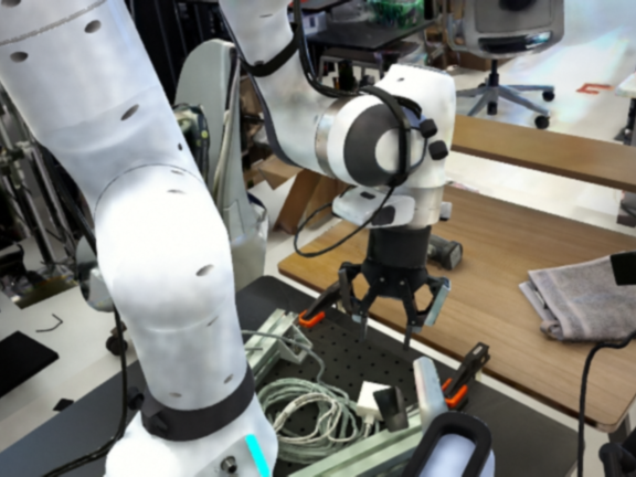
Along the camera's viewing axis, how much farther is the coiled gray cable at pixel (x=298, y=447) than the spot at (x=201, y=252)?

31.9 centimeters

Measure the spot at (x=287, y=25) to the coiled gray cable at pixel (x=298, y=447), straight line.

50.9 centimeters

Does the camera see the spot at (x=287, y=25) from a shorter distance than the spot at (x=275, y=272)? (yes/no)

yes

What's the as-the-crow-flies distance from the spot at (x=242, y=316) to the spot at (x=617, y=177)?

68.6 centimeters

For this image, determine the depth of the spot at (x=617, y=177).

105.9 centimeters

Checking: how far is the spot at (x=201, y=252) from the spot at (x=275, y=272)?

194.8 centimeters

Could you tell me how far apart the spot at (x=541, y=424) and the spot at (x=541, y=359) really are?

12.6 centimeters

